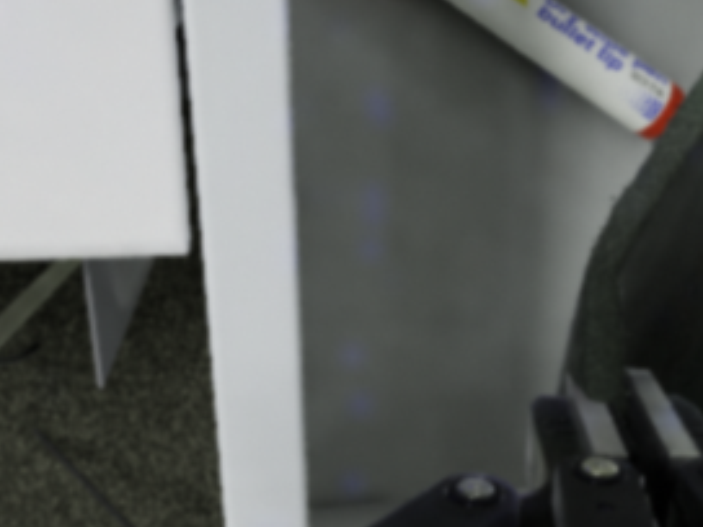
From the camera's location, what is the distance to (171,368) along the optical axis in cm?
105.2

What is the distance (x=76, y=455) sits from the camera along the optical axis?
3.479 feet

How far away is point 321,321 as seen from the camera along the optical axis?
0.32 m

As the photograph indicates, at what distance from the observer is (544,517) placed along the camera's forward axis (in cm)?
11.7

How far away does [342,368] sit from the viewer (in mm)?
322

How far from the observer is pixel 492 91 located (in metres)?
0.30

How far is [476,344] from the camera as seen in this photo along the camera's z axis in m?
0.33

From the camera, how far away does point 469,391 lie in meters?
0.33

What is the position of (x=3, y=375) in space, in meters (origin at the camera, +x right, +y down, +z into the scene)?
(-0.400, 0.134, 1.023)

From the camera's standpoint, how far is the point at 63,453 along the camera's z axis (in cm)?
105.7

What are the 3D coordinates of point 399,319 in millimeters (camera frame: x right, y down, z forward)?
(18, 21, 320)

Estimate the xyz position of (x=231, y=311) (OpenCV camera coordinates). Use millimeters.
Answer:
(-23, 10, 171)
